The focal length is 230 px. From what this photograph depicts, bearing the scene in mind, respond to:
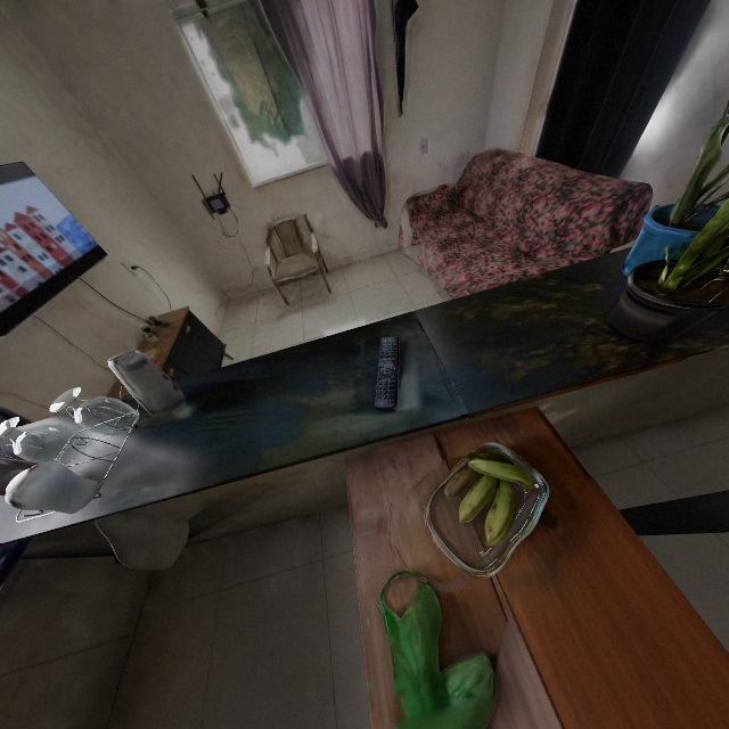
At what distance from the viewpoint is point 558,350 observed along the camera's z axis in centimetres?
48.8

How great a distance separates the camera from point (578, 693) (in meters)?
0.37

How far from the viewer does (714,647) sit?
367 mm

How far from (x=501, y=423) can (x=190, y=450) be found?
805 mm

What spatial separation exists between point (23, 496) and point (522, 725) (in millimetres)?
911

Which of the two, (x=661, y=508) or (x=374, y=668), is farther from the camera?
(x=661, y=508)

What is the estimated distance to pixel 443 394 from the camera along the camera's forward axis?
1.579 ft

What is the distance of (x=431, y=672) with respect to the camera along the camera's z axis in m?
0.40

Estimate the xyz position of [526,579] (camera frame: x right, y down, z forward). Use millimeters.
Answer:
(325, 430, 455)

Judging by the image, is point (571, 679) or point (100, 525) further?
point (100, 525)

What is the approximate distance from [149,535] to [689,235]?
158.4cm

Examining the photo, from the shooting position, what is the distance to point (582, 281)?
593 millimetres

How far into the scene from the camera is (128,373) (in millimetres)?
526

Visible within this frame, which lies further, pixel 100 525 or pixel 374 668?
pixel 100 525

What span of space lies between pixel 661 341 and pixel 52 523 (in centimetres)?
131.0

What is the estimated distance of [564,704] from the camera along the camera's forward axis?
0.36m

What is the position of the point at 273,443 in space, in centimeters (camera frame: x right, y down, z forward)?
(-19.8, 17.3, 49.5)

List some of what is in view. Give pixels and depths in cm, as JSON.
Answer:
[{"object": "black remote control", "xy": [386, 402], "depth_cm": 47.1}, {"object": "green plastic bag", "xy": [449, 705], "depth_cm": 36.7}, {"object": "green bananas", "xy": [481, 492], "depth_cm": 48.8}, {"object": "dark plant pot", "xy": [695, 287], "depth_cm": 40.5}]
